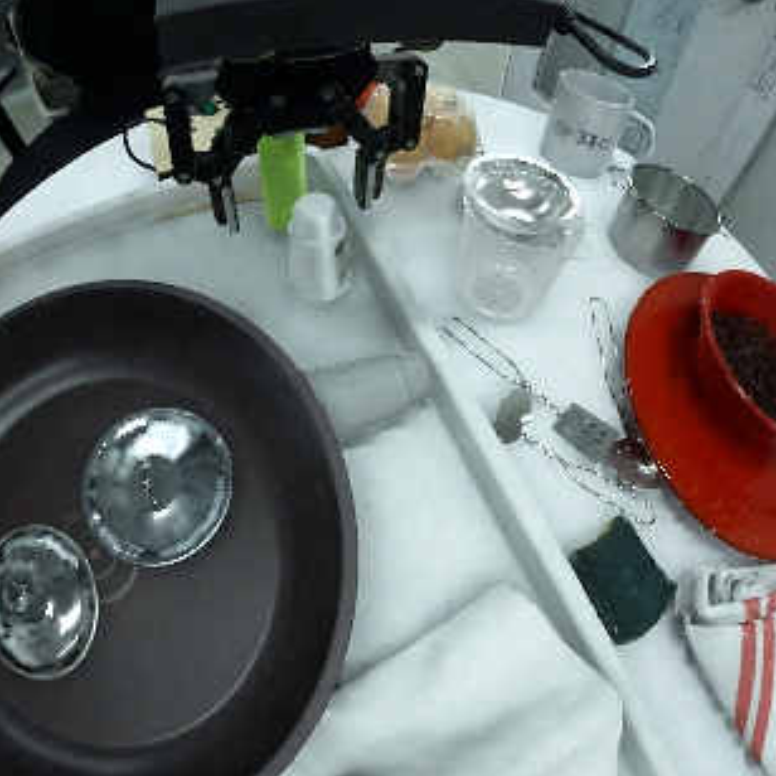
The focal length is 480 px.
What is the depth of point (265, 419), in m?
0.268
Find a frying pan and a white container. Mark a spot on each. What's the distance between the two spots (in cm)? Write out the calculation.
Frying pan: at (119, 757), depth ≈ 16.0 cm
White container: at (313, 283), depth ≈ 32.3 cm
Offset in the image plane ≈ 27.4 cm
Depth offset = 32.3 − 16.0 = 16.3 cm
Straight-line distance = √(offset in the image plane² + depth offset²) = √(27.4² + 16.3²) = 31.9 cm
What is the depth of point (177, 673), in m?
0.194
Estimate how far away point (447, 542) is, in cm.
25.1
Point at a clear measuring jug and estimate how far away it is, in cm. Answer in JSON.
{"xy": [502, 210], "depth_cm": 33.9}
